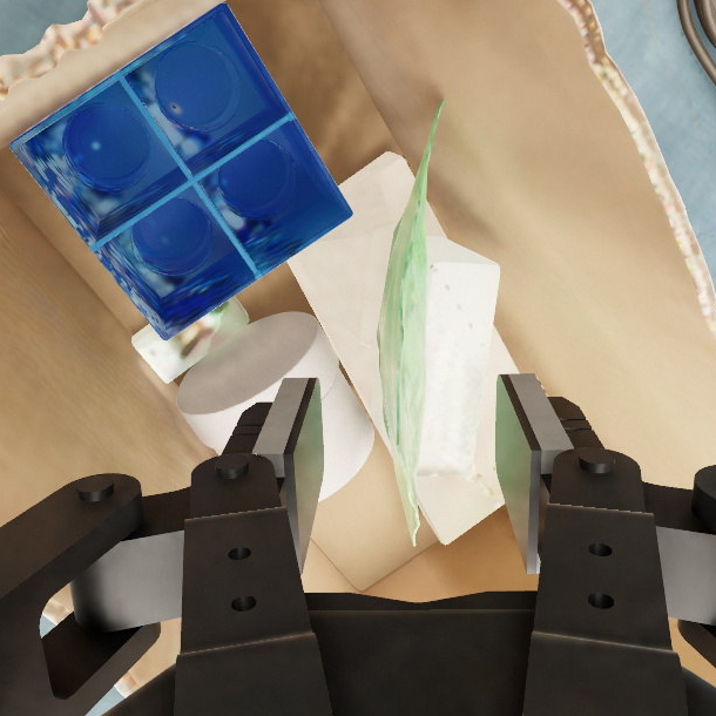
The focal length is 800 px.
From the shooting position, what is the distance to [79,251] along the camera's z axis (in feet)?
0.87

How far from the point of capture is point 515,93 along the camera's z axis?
0.523 ft

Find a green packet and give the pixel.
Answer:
(398, 337)

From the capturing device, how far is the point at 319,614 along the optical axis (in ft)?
0.28

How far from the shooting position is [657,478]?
0.827ft

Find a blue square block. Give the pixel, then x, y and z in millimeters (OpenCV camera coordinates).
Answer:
(139, 163), at (-71, -63, 258)

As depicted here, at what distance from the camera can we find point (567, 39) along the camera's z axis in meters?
0.13

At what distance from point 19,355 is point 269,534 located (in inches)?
4.52

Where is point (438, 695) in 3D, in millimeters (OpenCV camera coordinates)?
(7, 31, 74)

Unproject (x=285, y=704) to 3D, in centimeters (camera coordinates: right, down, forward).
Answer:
(-0.6, 2.7, 6.2)

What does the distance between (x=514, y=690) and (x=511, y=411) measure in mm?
70

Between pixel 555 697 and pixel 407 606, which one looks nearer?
pixel 555 697

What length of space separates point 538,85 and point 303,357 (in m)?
0.12

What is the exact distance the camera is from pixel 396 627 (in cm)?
8.3

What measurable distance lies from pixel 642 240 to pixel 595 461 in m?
0.06

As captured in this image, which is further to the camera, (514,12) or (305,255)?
(305,255)

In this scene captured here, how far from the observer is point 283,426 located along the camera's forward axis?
0.13 m

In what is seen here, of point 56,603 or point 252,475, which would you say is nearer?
point 252,475

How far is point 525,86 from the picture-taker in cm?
15.3
